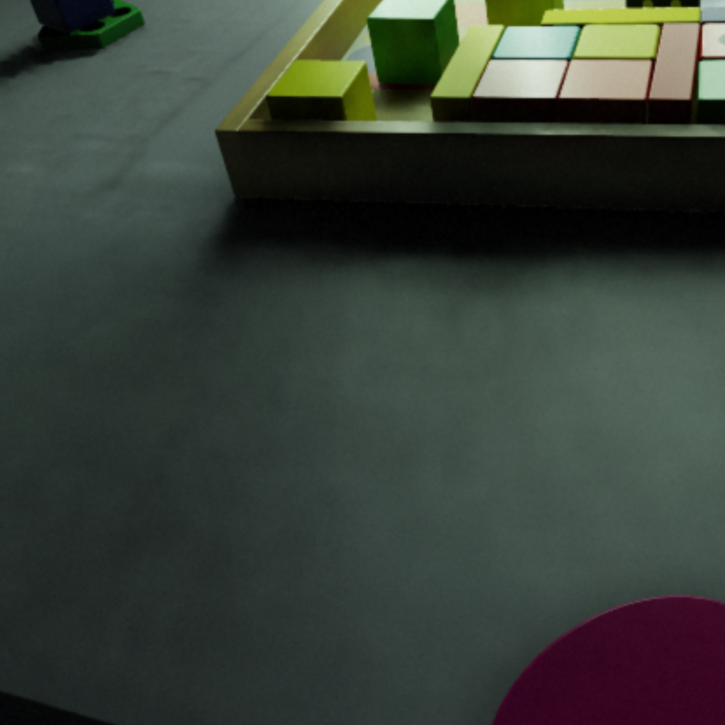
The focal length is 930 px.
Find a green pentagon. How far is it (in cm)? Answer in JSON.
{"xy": [88, 34], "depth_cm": 46.6}
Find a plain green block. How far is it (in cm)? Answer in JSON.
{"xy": [414, 48], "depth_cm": 37.7}
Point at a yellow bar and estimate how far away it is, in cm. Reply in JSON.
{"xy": [484, 42], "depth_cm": 34.4}
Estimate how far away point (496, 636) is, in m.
0.192
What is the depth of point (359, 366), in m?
0.261
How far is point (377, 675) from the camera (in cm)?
18.8
